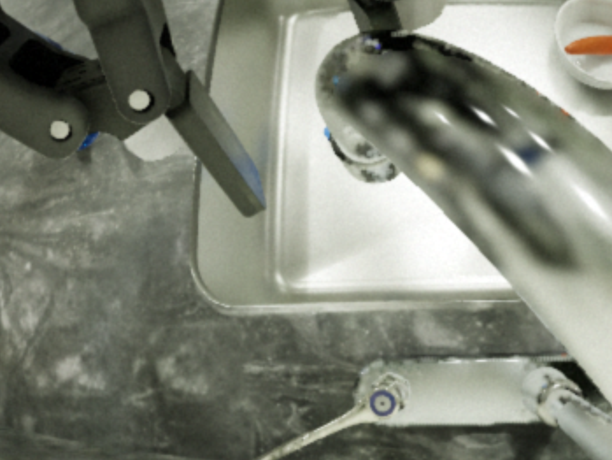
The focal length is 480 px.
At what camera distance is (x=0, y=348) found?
1.473 ft

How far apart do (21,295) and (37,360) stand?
0.226ft

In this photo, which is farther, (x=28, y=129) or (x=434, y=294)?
(x=434, y=294)

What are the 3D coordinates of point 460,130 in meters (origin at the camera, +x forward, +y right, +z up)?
(0.046, 0.015, 0.010)

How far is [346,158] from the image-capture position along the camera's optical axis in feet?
0.44

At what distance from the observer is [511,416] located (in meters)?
0.27

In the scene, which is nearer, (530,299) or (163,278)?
(530,299)

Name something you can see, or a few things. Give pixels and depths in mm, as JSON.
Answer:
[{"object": "faucet handle", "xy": [384, 397], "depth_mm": 260}]

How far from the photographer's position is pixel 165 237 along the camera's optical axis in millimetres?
399

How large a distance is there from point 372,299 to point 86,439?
314mm

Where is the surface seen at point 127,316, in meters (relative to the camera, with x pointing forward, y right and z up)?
(0.399, -0.159, -0.070)

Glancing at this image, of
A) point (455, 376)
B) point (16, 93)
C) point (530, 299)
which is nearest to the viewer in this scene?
point (530, 299)

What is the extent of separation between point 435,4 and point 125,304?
373 millimetres

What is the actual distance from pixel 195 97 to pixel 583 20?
1.723 ft

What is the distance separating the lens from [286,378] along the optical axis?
0.35 meters

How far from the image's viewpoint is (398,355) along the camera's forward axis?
0.33 m

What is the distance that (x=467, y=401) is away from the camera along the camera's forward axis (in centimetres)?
28.3

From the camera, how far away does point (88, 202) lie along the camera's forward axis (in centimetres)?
43.5
